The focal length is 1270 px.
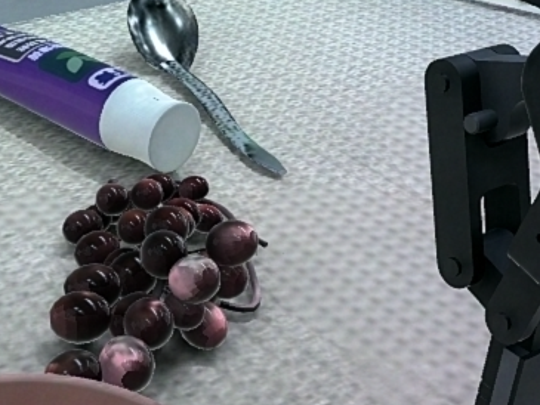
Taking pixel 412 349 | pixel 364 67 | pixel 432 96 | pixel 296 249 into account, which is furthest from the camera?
pixel 364 67

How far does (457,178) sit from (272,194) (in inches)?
8.88

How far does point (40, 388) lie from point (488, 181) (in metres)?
0.130

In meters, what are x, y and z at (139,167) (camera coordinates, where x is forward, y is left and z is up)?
(0.548, 0.056, 0.015)

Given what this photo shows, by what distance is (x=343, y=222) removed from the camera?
530 mm

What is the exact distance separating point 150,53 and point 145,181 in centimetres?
17.0

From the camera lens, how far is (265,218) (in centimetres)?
52.4

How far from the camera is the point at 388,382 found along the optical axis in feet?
1.430

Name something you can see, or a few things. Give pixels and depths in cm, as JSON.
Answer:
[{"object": "toothpaste tube", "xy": [6, 58], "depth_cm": 56.8}, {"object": "silver spoon", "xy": [164, 27], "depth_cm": 65.2}]

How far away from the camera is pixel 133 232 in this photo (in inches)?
18.21

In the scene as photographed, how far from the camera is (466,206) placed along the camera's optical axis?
32.2 centimetres

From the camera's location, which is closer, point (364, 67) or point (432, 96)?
point (432, 96)

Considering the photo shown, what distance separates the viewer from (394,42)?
71.8 cm

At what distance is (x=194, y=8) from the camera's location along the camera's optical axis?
28.55 inches

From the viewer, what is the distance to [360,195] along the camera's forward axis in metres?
0.552

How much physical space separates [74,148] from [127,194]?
80 mm

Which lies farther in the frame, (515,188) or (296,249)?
(296,249)

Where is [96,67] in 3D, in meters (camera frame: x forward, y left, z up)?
(0.550, 0.075, 0.059)
